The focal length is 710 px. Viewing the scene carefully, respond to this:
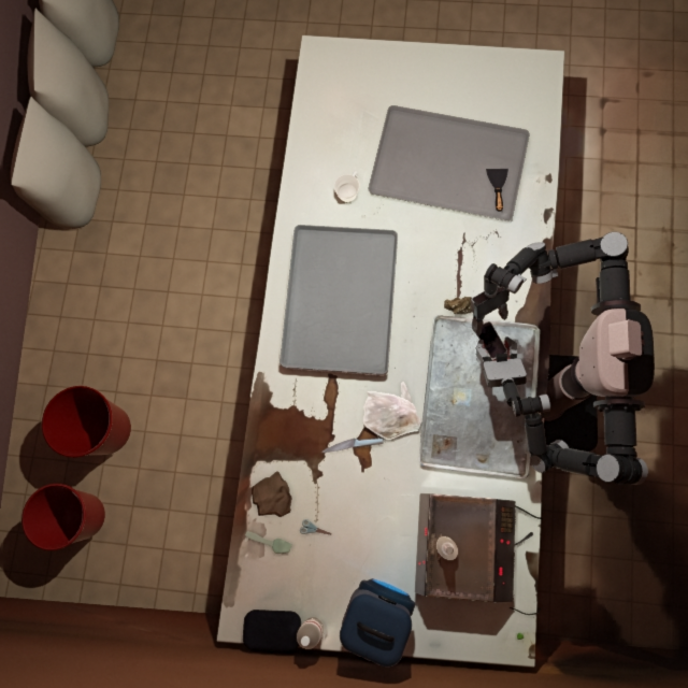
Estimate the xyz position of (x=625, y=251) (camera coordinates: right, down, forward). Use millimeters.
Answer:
(993, -329, 2506)

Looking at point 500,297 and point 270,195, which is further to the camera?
point 270,195

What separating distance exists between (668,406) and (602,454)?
1.447 ft

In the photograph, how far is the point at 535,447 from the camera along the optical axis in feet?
8.295

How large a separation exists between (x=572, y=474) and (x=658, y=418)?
1.820 feet

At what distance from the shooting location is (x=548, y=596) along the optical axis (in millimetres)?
3613

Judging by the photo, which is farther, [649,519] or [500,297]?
[649,519]

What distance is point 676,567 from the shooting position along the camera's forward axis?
11.837ft

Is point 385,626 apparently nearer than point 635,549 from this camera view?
Yes

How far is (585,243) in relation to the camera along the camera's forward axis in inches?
99.65

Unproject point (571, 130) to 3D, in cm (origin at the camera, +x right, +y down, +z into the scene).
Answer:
(134.2, -125.9, 418.5)

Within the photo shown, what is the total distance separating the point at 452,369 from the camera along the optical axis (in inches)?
119.05

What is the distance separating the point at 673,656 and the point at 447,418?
1.644 meters

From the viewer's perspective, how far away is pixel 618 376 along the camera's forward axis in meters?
2.382

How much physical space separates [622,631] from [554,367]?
136.4 centimetres

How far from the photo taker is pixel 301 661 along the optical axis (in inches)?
106.55

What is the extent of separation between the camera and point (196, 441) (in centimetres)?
390.1
